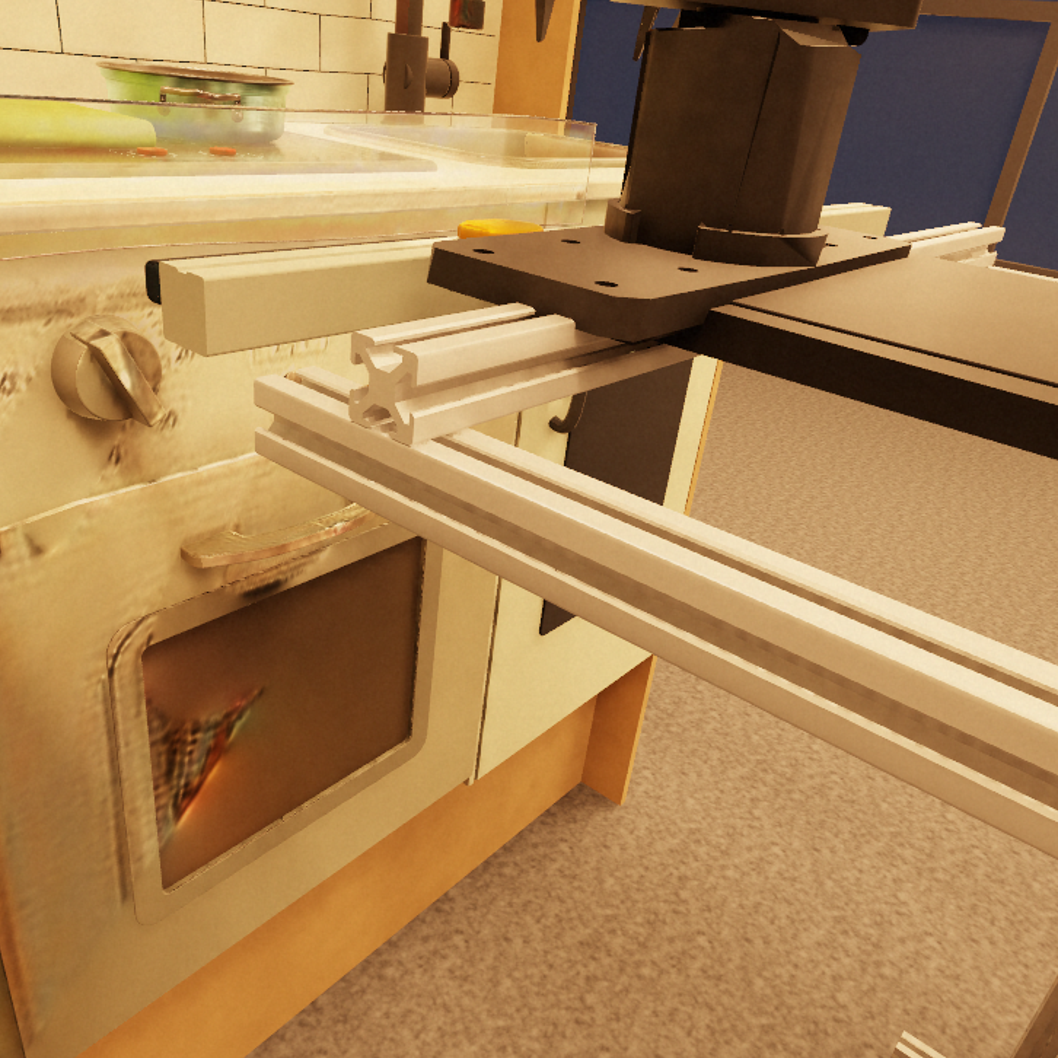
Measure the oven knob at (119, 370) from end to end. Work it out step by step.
Physical size ~ 3.9 cm
Edge pixels: (51, 370), (161, 370)
Size in the image = 161 - 51 = 110 px
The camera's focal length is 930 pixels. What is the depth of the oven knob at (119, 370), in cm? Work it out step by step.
Distance = focal length * physical size / size in the image = 930 * 3.9 / 110 = 33.0 cm
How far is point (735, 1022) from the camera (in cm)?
78.6
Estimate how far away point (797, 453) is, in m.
2.040
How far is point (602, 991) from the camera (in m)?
0.799
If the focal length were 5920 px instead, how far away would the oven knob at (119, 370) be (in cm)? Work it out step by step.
Distance = focal length * physical size / size in the image = 5920 * 3.9 / 110 = 209.9 cm
